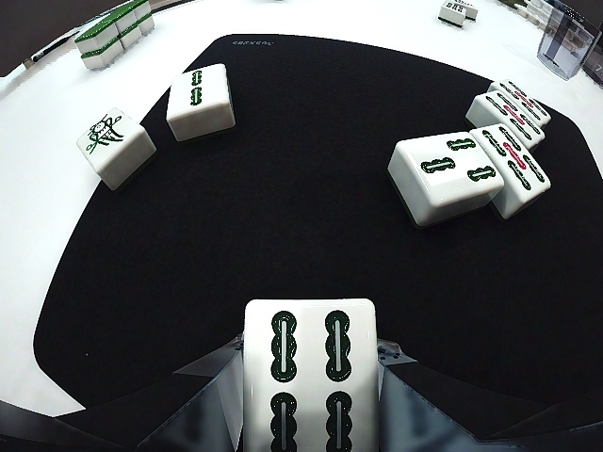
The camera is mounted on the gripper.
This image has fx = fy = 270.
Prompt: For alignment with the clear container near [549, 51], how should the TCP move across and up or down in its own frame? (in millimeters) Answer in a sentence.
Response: To line the gripper up with the clear container near [549, 51] in its own frame, it should move 310 millimeters to the right and 256 millimeters up.

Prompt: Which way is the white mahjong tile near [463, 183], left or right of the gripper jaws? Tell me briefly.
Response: Right, judging by the image.

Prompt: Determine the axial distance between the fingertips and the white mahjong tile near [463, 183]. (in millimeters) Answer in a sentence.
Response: The white mahjong tile near [463, 183] is 19 millimeters ahead.

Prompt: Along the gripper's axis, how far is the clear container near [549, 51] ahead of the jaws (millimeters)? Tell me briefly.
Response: Close to 122 millimeters.

